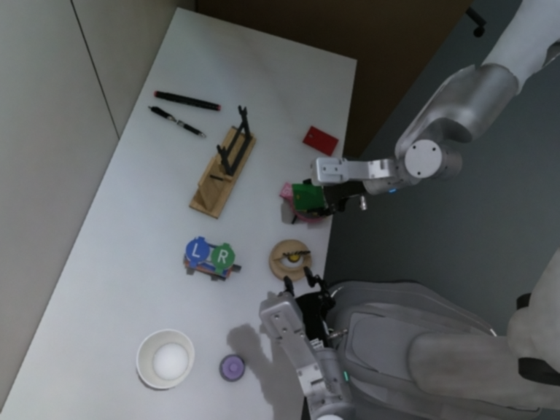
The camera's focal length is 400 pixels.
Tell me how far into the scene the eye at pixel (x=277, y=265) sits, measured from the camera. 81.4 cm
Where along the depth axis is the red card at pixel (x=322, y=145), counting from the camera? 97.2 cm
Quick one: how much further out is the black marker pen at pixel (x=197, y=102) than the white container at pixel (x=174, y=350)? 20.6 cm
